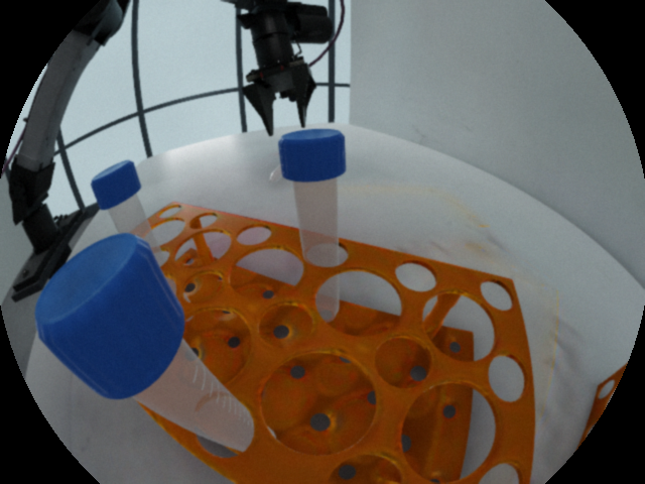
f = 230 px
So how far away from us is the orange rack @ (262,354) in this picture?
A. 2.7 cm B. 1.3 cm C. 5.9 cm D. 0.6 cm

C.

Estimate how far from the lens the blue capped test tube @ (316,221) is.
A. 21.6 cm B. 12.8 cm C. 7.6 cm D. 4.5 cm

C.

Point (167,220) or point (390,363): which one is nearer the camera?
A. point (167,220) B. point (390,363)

B.

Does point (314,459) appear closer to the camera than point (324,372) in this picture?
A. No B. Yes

B.

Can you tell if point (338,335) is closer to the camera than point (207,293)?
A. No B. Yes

B.

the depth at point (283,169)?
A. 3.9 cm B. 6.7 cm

B.

